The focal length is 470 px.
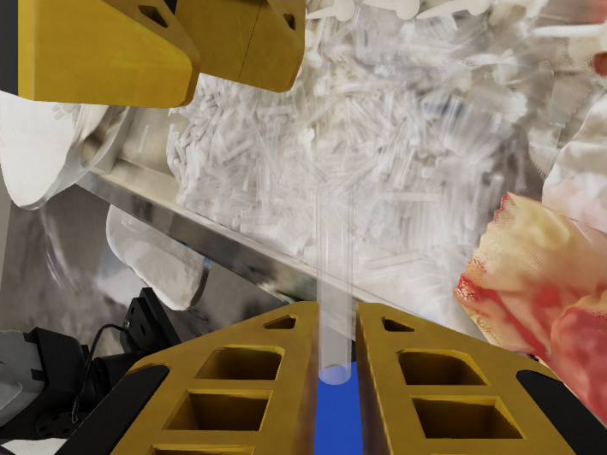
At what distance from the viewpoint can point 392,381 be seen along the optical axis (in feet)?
0.206

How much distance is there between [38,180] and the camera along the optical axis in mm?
707

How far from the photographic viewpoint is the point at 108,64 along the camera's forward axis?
0.361 feet

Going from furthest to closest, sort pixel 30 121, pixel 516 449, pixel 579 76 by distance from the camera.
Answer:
pixel 30 121 → pixel 579 76 → pixel 516 449

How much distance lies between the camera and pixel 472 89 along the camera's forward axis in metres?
0.267

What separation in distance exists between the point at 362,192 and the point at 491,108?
0.101m

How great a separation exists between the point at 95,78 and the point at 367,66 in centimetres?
24.3

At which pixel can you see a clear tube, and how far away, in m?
(329, 220), 0.081 m

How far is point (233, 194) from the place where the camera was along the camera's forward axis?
17.01 inches

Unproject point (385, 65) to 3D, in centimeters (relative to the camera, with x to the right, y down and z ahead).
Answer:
(5.6, -10.9, 31.2)

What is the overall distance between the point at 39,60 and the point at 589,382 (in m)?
0.211

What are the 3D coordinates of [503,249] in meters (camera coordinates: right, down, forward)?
(0.099, 0.011, 0.225)

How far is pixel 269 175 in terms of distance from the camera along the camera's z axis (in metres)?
0.395

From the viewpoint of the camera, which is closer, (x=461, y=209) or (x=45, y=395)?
(x=461, y=209)

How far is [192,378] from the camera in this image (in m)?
0.065

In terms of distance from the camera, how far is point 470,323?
0.840 ft

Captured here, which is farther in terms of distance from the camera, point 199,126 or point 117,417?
point 199,126

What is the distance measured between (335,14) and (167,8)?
228 mm
